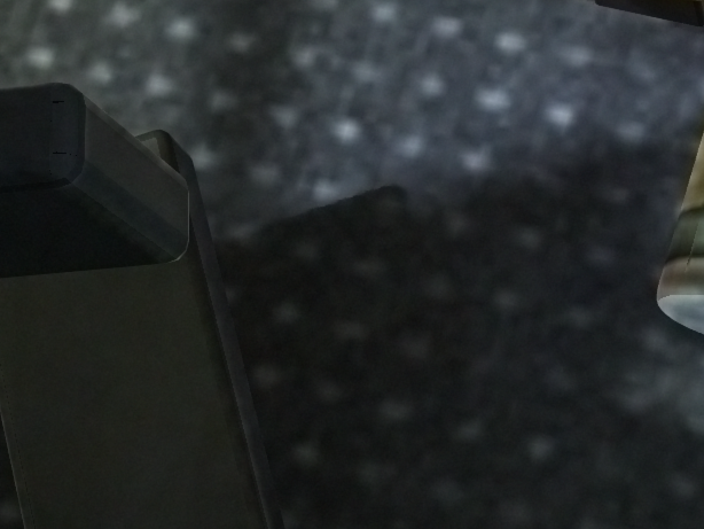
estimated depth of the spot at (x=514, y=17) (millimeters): 856
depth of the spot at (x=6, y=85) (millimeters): 902
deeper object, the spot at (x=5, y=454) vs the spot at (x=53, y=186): spot at (x=5, y=454)
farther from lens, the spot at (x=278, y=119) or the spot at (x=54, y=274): spot at (x=278, y=119)
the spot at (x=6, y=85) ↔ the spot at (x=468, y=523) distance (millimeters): 265
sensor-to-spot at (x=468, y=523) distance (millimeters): 807
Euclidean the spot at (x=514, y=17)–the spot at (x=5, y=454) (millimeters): 259
